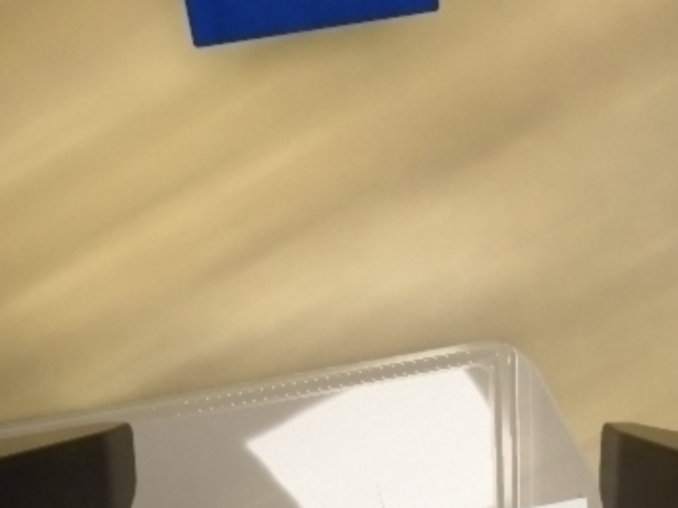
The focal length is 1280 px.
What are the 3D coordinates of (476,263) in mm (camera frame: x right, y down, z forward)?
(40, 3, 374)

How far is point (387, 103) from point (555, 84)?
0.046 meters

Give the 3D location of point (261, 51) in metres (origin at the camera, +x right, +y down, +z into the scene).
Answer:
(-0.019, -0.051, 0.324)

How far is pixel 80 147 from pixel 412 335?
4.54 inches

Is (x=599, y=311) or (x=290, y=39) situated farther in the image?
(x=599, y=311)

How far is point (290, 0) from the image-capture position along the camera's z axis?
0.858 feet

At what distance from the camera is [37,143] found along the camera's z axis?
0.331 m

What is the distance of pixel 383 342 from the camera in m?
0.386

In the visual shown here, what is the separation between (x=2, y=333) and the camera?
0.364 metres

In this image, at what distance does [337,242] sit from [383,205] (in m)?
0.017

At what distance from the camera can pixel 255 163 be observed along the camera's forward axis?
0.343 meters

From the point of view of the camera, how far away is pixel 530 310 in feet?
1.270

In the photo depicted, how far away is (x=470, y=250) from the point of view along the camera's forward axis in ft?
1.215

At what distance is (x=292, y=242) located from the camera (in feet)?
1.180

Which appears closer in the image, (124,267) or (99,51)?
(99,51)

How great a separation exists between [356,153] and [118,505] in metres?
0.188

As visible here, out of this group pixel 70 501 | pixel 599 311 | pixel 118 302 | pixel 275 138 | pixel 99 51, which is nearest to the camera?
pixel 70 501

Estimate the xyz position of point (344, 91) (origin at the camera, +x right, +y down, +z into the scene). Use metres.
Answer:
(0.002, -0.042, 0.334)

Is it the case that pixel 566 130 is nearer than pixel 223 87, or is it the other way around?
pixel 223 87

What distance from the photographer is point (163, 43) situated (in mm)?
319

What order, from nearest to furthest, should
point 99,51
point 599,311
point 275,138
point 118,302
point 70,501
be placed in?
point 70,501 → point 99,51 → point 275,138 → point 118,302 → point 599,311

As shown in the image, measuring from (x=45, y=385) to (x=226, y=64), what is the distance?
4.53 inches
